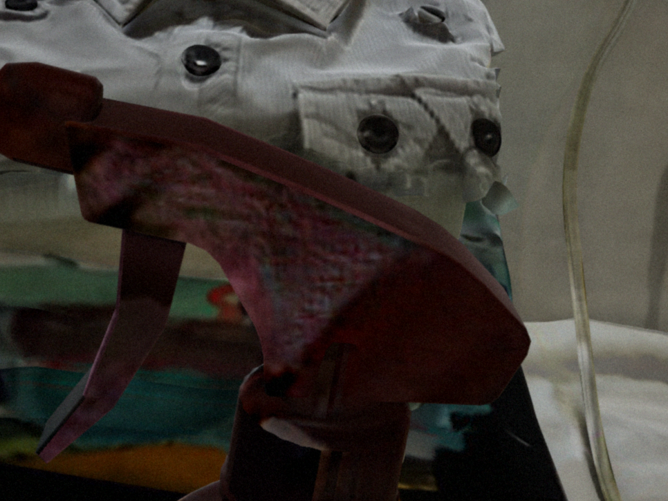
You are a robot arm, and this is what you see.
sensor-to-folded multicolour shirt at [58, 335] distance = 31.8cm
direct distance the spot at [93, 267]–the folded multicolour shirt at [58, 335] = 2.8cm
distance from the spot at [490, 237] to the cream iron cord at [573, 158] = 12.9cm
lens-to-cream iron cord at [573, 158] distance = 46.7cm
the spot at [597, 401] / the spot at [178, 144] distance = 35.9cm
